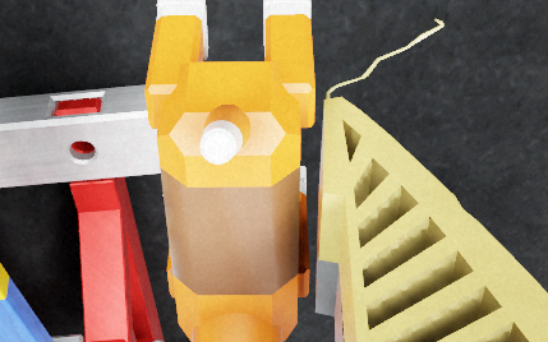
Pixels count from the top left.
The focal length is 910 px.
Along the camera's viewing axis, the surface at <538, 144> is 21 cm out.
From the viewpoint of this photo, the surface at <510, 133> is 21 cm away.
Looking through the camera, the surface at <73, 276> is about 24 cm away.
